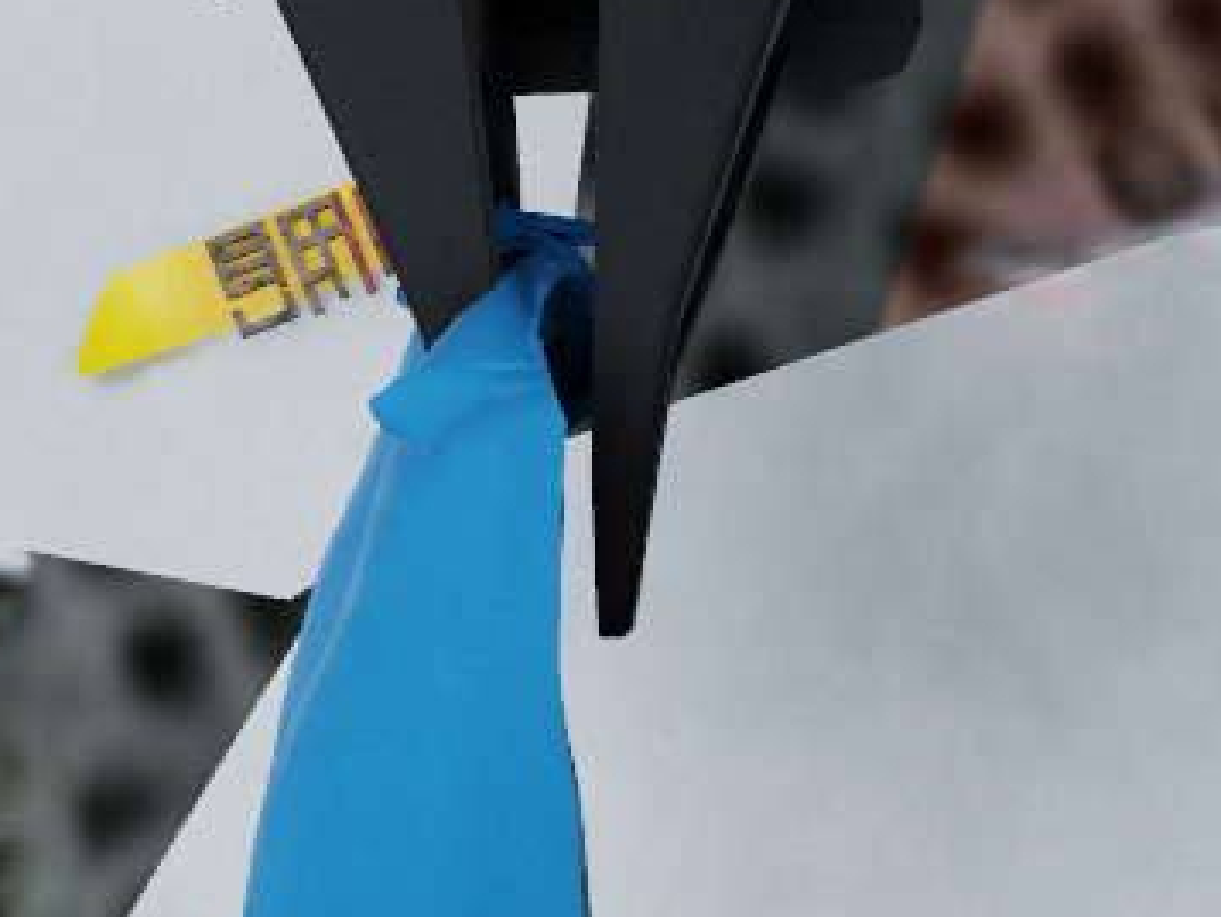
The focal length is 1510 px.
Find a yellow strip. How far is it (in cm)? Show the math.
Location: (258, 248)
Endpoints: (203, 239), (240, 334)
Size in the image = √((240 − 203)² + (334 − 239)²) = 102 px
Physical size ≈ 2.6 cm
Depth = focal length × physical size ÷ size in the image = 1510 × 2.6 ÷ 102 = 38.5 cm
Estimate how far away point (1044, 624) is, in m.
0.370
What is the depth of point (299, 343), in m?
0.379
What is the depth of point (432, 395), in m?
0.136
